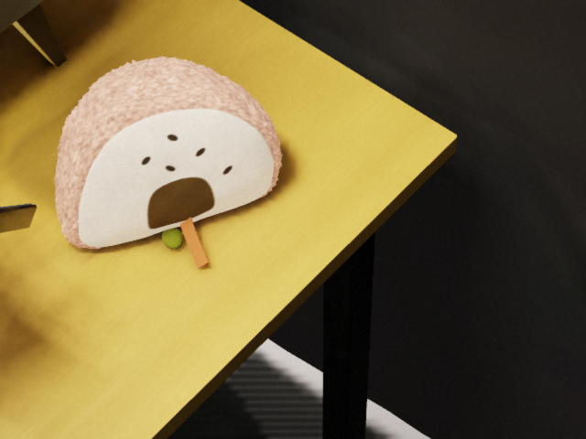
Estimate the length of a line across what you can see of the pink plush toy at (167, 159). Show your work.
Actual size ~ 21.3 cm
Opposite edges: (59, 140), (278, 179)
Size in pixels = sqrt((278 - 59)**2 + (179 - 140)**2) = 222 px
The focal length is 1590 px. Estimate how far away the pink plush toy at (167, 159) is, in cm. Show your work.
Depth = focal length * actual size / size in pixels = 1590 * 21.3 / 222 = 152.6 cm
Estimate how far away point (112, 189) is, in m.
1.477
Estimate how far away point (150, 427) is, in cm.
141.4
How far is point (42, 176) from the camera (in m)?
1.579
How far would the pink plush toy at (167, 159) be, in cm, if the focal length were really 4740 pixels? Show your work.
Depth = focal length * actual size / size in pixels = 4740 * 21.3 / 222 = 454.8 cm
